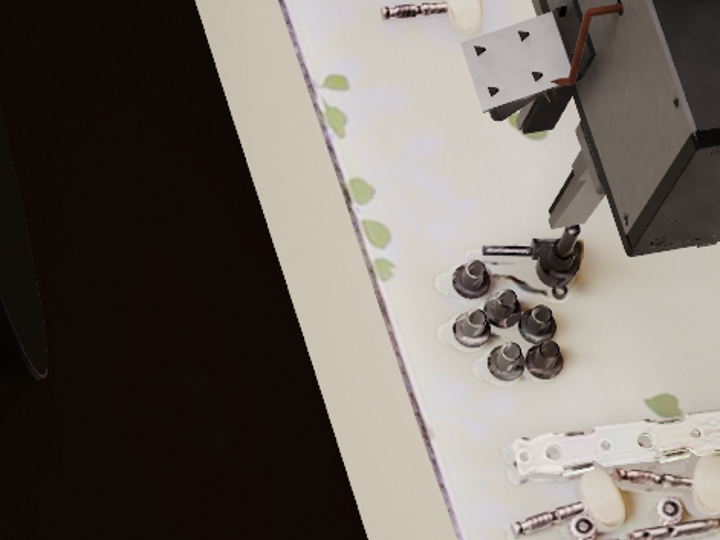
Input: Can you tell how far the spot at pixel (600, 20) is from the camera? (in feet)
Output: 4.5 ft
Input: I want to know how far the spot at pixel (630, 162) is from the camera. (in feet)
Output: 4.5 ft
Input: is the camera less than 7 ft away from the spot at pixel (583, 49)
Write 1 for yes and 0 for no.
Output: 1
